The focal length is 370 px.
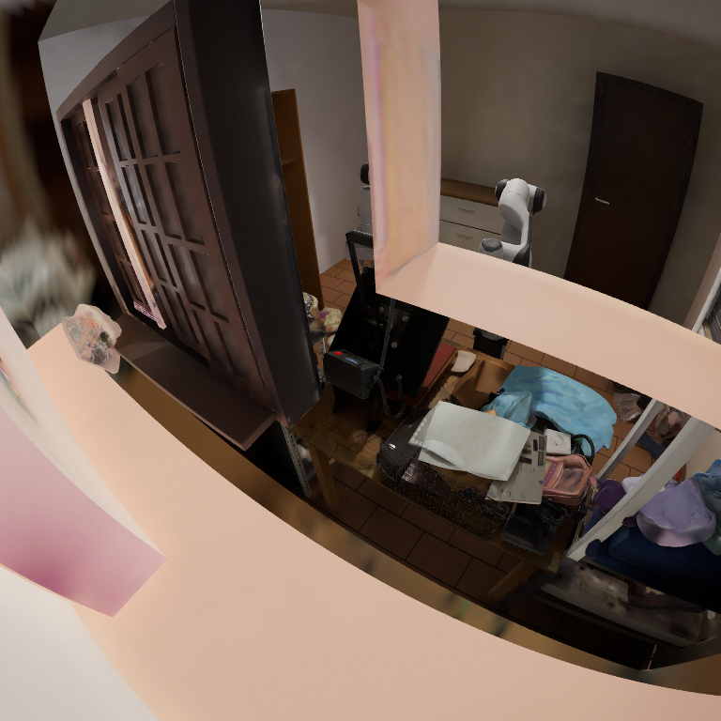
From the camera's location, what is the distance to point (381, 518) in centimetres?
178.0

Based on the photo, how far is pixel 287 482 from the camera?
197.4cm

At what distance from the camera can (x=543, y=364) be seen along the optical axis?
8.261 ft

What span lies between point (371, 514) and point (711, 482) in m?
1.55

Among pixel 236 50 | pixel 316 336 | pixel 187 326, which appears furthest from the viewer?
pixel 316 336

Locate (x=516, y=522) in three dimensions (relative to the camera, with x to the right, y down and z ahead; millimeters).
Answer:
(445, 461, 912)

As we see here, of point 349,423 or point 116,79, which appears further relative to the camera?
point 349,423

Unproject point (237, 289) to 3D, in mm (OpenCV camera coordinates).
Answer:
(-250, -144, 707)

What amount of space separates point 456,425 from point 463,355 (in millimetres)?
590

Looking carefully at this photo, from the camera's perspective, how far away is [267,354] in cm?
80.2

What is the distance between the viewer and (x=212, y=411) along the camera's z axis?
3.266ft

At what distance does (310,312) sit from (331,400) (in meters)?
0.36

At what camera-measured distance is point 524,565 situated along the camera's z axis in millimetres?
1018

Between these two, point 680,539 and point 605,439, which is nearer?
point 680,539

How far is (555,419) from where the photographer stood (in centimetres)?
115.1

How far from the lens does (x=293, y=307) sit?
81.8 cm

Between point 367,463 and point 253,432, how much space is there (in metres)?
0.44
